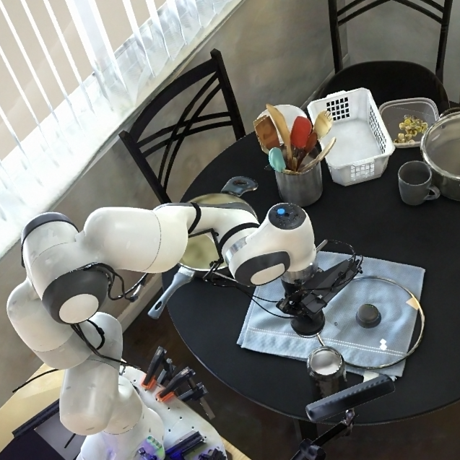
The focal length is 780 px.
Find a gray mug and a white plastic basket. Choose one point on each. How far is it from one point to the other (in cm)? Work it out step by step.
Gray mug: pixel (410, 185), depth: about 212.5 cm
White plastic basket: pixel (358, 153), depth: about 235.8 cm
Offset in the image plane: about 13.5 cm
Depth offset = 235.8 - 212.5 = 23.3 cm
Distance = sqrt(offset in the image plane^2 + depth offset^2) = sqrt(13.5^2 + 23.3^2) = 26.9 cm
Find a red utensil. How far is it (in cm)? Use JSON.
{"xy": [302, 134], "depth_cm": 221.4}
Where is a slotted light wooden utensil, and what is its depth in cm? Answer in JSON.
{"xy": [324, 125], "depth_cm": 216.9}
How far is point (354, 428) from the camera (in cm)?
264.5
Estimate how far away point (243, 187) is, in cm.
229.6
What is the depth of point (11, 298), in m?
1.37
